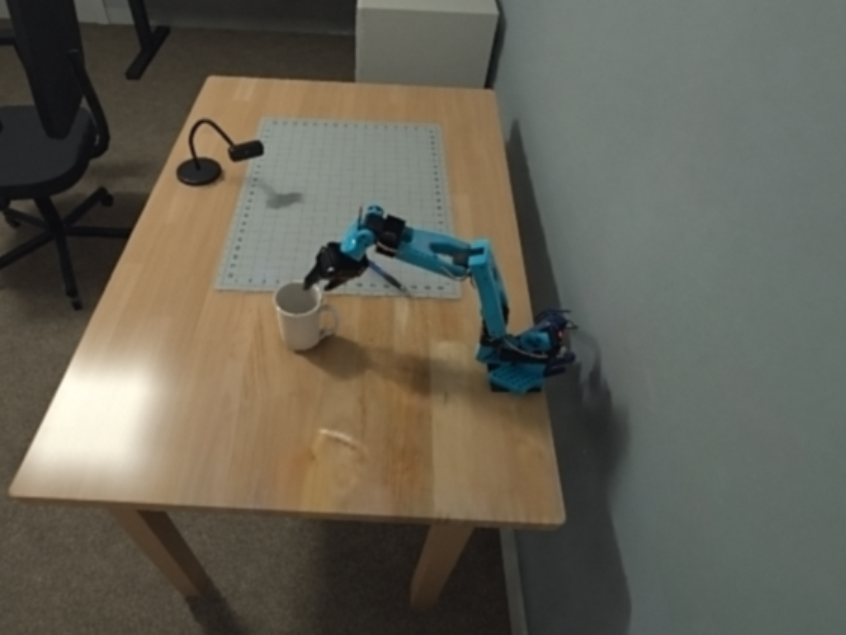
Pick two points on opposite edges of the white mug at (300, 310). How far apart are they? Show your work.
Physical size ≈ 10.7 cm
Edges: (283, 285), (319, 339)
Size in pixels = √((319 - 283)² + (339 - 285)²) = 65 px
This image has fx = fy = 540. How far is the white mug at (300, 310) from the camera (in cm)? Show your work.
Distance from the camera = focal length · physical size / size in pixels = 540 · 10.7 / 65 = 88.9 cm
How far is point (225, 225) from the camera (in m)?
1.111
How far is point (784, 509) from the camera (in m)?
0.508
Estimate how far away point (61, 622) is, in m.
1.299
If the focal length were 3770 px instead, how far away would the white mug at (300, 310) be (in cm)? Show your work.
Distance from the camera = focal length · physical size / size in pixels = 3770 · 10.7 / 65 = 620.6 cm
